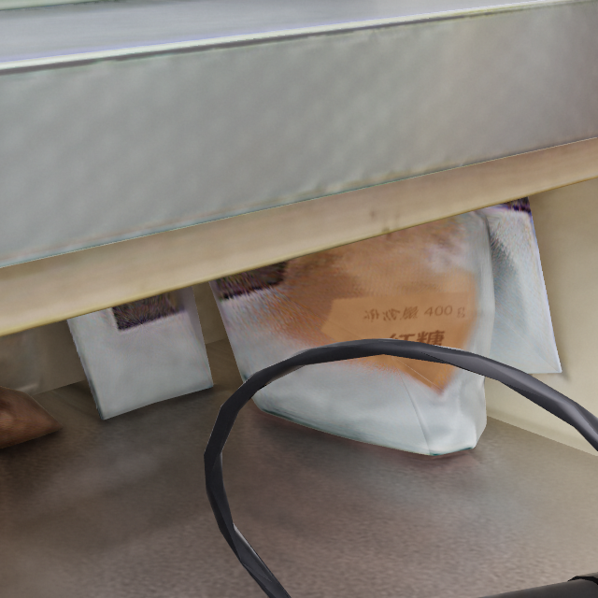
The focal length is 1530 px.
- the point at (155,352) z distance from camera: 43.6in.
- the point at (155,352) to the point at (354,250) straight line: 7.2in.
- the point at (501,213) depth value: 39.3in.
- the point at (179,297) observed depth: 44.7in.
